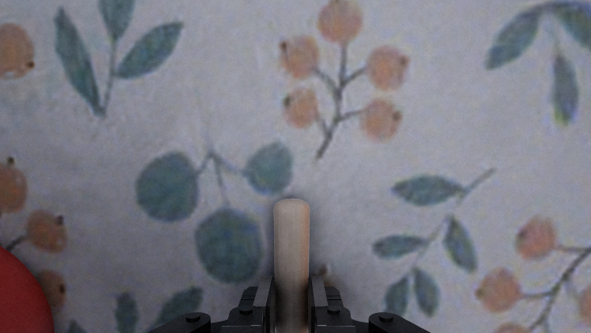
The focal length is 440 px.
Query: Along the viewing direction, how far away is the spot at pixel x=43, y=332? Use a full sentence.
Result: From the lens, the spot at pixel x=43, y=332 is about 20.3 centimeters away.
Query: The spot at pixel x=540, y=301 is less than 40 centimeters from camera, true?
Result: Yes.
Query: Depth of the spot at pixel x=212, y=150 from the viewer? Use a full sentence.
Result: The camera sees the spot at pixel x=212, y=150 at a depth of 20.3 centimeters.
